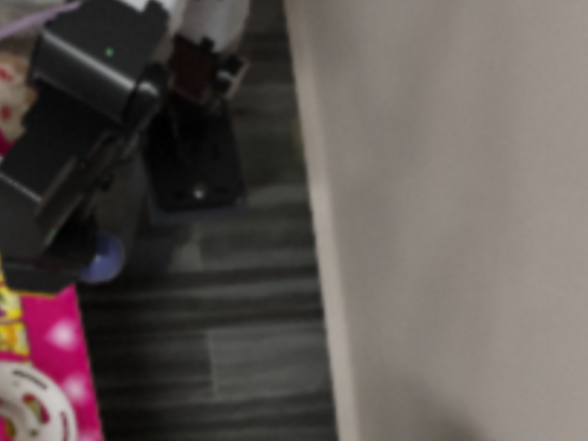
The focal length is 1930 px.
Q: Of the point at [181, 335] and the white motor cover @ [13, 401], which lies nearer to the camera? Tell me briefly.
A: Looks like the white motor cover @ [13, 401].
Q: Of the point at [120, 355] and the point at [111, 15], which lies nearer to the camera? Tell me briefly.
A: Looks like the point at [111, 15].
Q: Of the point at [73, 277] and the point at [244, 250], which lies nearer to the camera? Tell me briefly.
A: Looks like the point at [73, 277].
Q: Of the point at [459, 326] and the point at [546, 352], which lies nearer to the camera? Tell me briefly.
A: Looks like the point at [546, 352].
